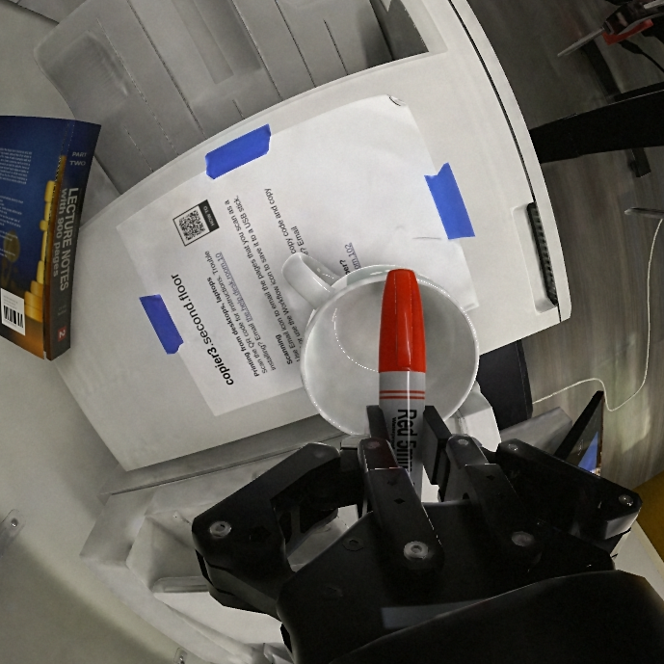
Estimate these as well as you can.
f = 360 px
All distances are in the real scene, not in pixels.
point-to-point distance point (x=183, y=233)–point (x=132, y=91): 191 mm
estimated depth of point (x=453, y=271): 293 mm
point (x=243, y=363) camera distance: 331 mm
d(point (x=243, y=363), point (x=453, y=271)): 208 mm
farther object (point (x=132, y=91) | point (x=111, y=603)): point (x=111, y=603)
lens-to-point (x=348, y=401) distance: 280 mm
